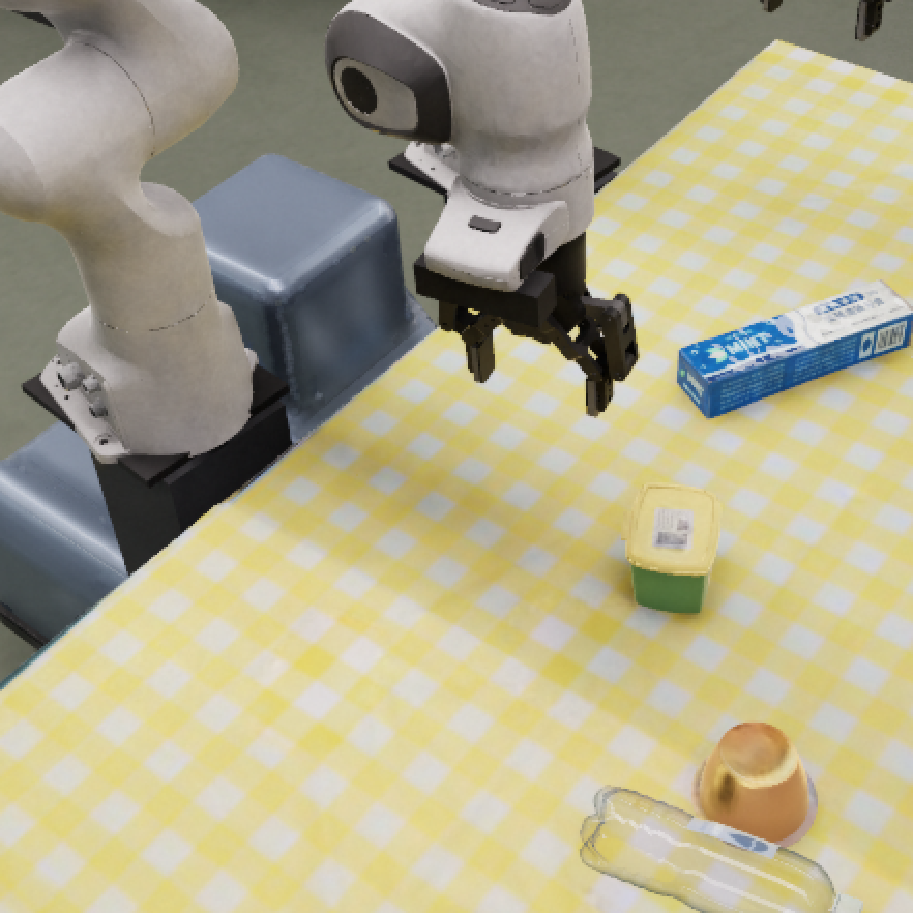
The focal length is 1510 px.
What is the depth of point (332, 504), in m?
1.330
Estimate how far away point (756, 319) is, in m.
1.484
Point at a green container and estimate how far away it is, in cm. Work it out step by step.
Location: (671, 580)
Edges: (657, 610), (678, 484)
Size in the image = sqrt((678 - 657)**2 + (610 - 484)**2) = 128 px
Actual size ~ 10.3 cm
Distance from the camera = focal length * actual size / size in the image = 1510 * 10.3 / 128 = 121.5 cm
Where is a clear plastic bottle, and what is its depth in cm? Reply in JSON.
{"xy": [661, 833], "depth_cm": 100.2}
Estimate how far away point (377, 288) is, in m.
1.655
